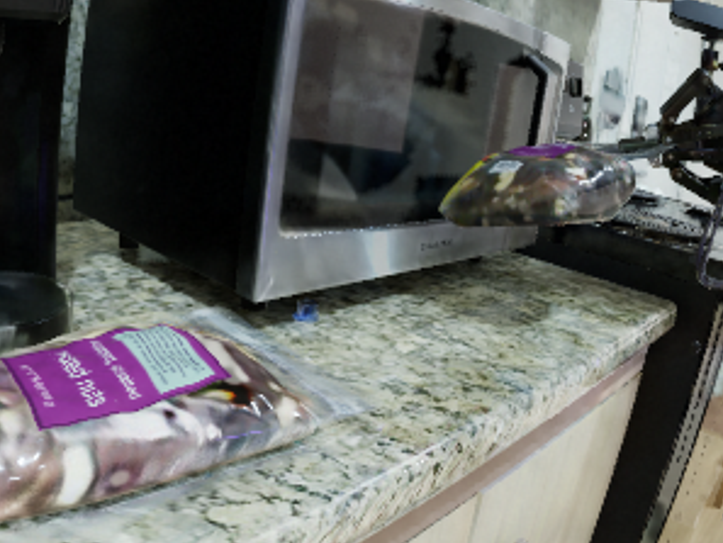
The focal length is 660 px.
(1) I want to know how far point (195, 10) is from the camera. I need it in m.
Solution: It's about 0.492 m away.
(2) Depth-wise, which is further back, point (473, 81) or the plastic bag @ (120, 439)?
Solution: It's point (473, 81).
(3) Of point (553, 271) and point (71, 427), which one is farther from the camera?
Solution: Probably point (553, 271).
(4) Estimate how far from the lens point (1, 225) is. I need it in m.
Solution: I'd say 0.459 m.
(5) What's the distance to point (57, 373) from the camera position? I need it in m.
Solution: Around 0.295 m.
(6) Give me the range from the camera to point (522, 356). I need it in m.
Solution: Its depth is about 0.528 m.
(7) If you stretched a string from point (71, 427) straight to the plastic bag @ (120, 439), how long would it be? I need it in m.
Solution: 0.023 m or so.
